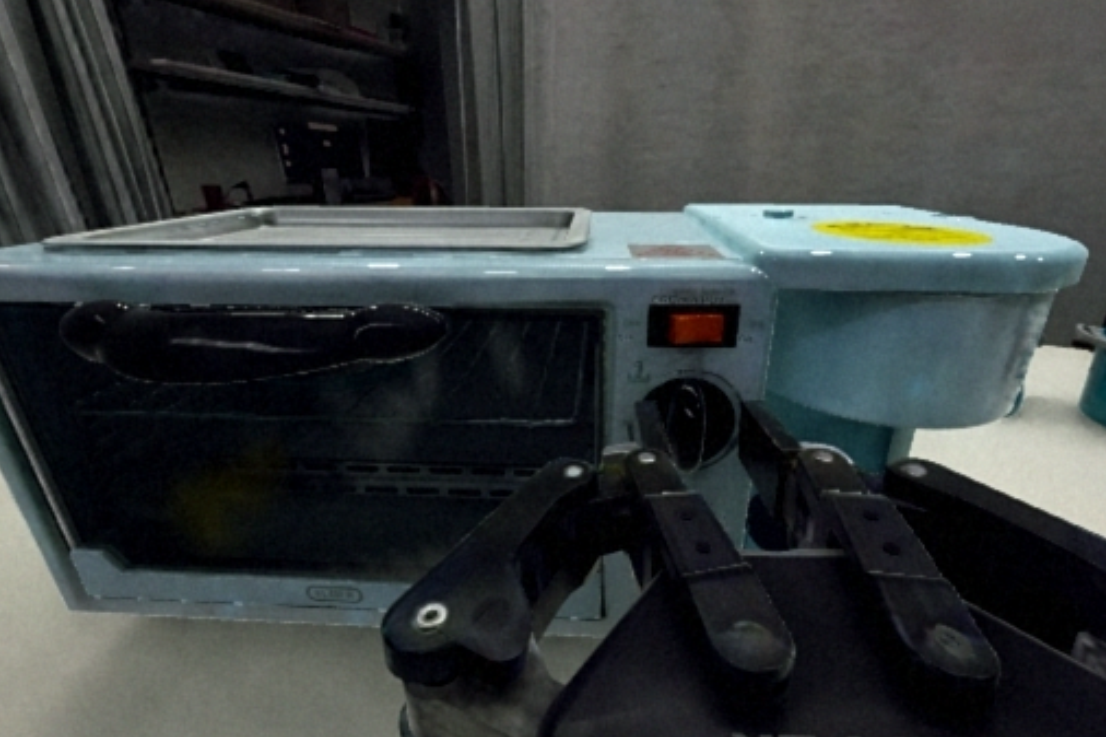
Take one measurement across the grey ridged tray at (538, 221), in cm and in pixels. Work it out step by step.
True span ≈ 22.9 cm
Opposite edges: (112, 229), (589, 229)
Span in pixels = 589 − 112 = 477 px
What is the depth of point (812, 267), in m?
0.165
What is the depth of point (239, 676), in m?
0.241
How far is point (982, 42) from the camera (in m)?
0.801
